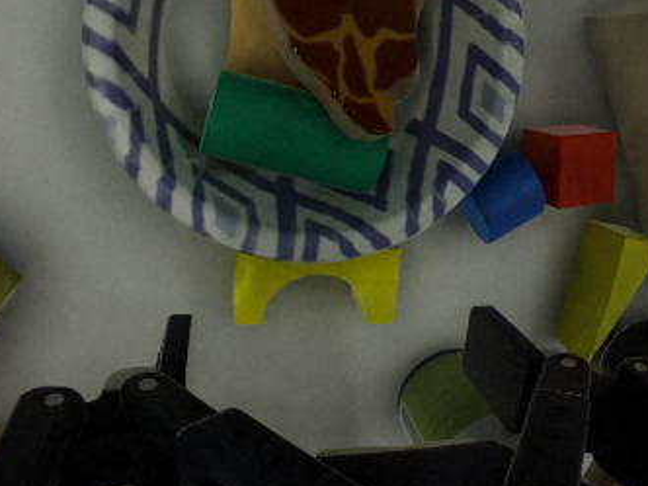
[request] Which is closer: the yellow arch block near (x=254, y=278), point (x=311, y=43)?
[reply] Point (x=311, y=43)
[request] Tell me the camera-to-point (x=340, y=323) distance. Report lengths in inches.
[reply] About 9.6 in
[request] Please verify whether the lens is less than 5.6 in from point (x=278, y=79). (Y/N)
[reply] N
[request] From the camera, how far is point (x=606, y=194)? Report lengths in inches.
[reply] About 8.4 in
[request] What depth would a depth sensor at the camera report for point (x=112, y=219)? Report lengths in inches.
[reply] About 8.4 in
